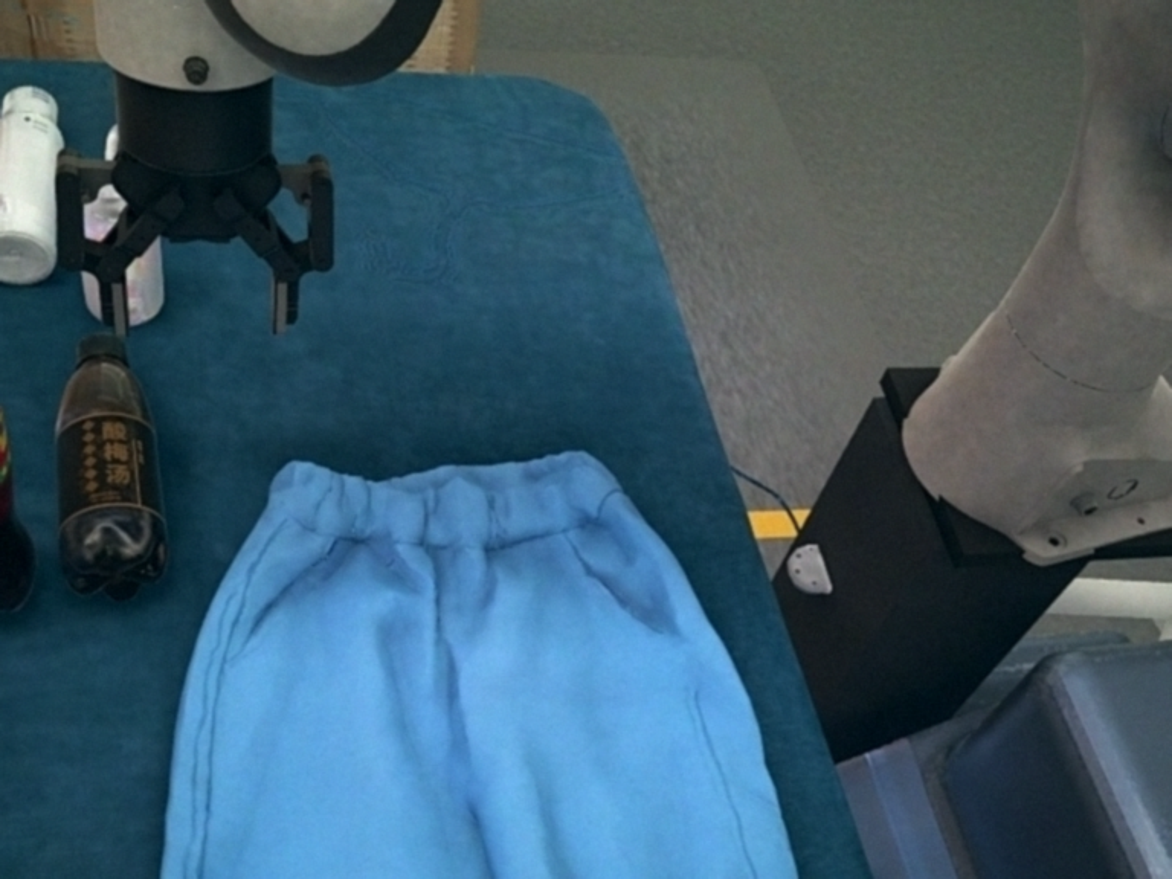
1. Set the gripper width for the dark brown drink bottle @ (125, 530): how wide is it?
Approx. 2.3 inches
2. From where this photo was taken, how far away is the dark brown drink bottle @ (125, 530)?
Approx. 28.7 inches
